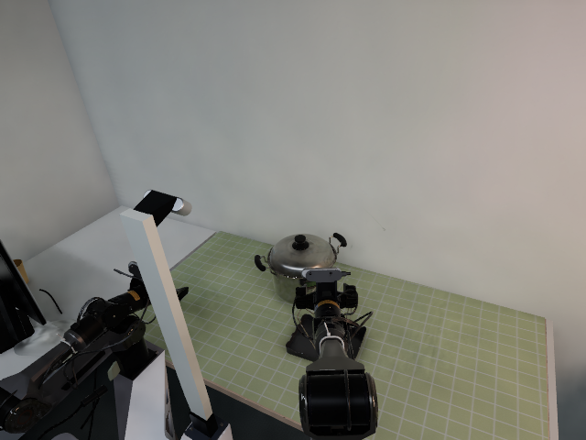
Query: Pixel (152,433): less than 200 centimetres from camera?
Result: Yes.
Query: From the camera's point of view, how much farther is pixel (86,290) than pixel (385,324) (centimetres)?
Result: 23.9 centimetres.
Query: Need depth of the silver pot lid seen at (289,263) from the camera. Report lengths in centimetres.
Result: 115.5 centimetres.
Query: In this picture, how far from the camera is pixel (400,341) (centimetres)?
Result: 107.2 centimetres.
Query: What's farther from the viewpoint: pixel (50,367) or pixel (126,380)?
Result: Pixel (126,380).
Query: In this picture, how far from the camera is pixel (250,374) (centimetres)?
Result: 101.5 centimetres.
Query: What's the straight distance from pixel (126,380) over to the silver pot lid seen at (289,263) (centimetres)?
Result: 54.5 centimetres.
